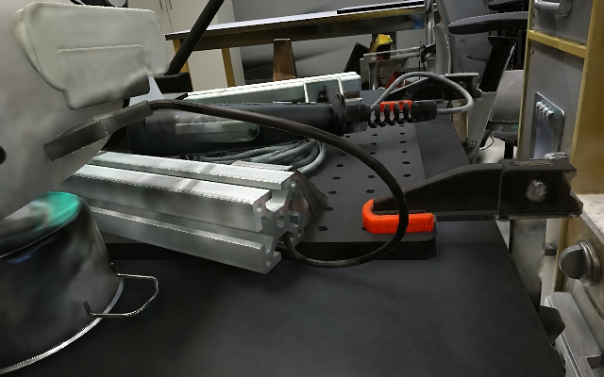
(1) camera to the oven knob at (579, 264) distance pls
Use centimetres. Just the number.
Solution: 52.1
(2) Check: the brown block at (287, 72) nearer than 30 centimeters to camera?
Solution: no
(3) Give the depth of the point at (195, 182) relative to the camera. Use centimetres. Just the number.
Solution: 23.3
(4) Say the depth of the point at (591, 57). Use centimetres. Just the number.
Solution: 50.5
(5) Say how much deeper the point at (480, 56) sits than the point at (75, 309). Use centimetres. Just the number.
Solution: 133.1
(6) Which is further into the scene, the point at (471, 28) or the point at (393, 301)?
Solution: point at (471, 28)
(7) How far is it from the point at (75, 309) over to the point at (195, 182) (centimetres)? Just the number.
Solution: 8.3
